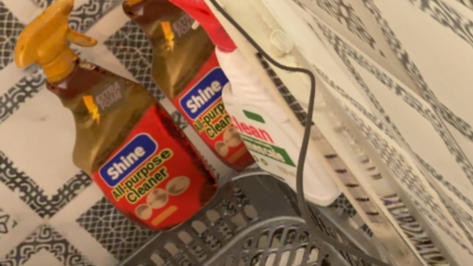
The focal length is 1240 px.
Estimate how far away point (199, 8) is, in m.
1.034
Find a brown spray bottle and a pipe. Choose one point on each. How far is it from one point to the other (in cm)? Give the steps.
Brown spray bottle: pixel (120, 111), depth ≈ 114.6 cm
Pipe: pixel (432, 251), depth ≈ 104.7 cm
Offset in the image plane ≈ 30.4 cm
Depth offset = 114.6 - 104.7 = 9.9 cm
Distance = sqrt(offset in the image plane^2 + depth offset^2) = sqrt(30.4^2 + 9.9^2) = 32.0 cm
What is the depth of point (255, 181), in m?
1.257
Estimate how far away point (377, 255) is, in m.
1.104
